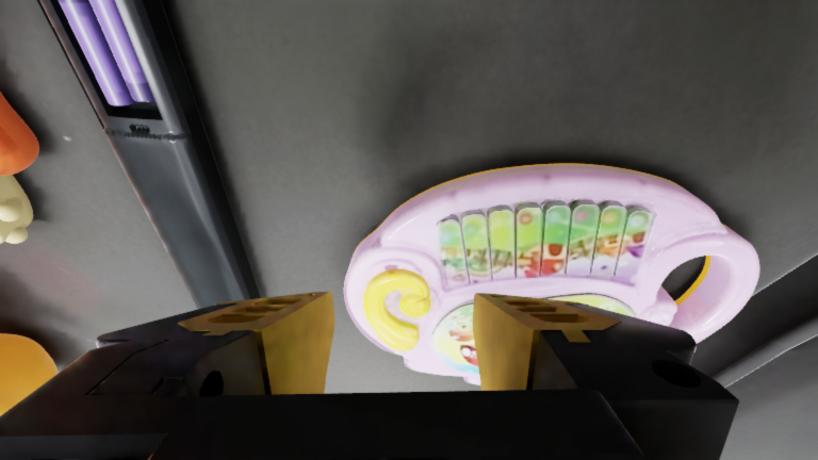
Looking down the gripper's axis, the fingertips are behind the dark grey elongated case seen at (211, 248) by 6 centimetres.
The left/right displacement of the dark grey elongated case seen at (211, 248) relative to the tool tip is 10 centimetres to the left.
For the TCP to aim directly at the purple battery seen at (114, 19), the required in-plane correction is 10 centimetres to the left and 10 centimetres up.
